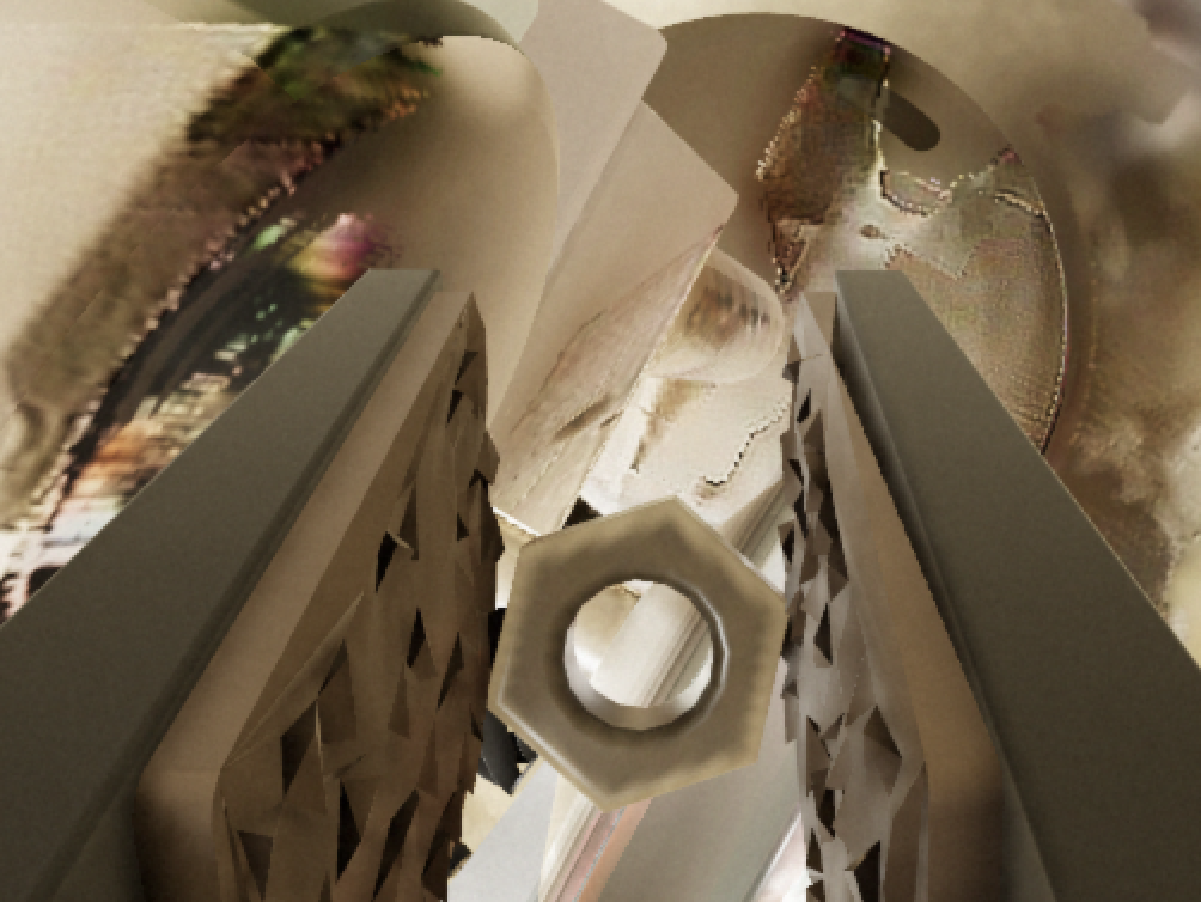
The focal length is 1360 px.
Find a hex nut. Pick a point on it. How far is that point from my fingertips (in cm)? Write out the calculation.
Where the fingertips would meet: at (640, 485), depth ≈ 8.1 cm
Hex nut: at (529, 661), depth ≈ 7.7 cm
Forward = object depth - fingertip depth = 7.7 - 8.1 = -0.4 cm
Right of the fingertips ≈ -0.6 cm
Down from the fingertips ≈ 1.0 cm
Distance = √(forward² + right² + down²) = √((-0.4)² + (-0.6)² + 1.0²) = 1.2 cm
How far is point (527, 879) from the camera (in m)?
1.078
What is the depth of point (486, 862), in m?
1.083
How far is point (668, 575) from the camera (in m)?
0.077
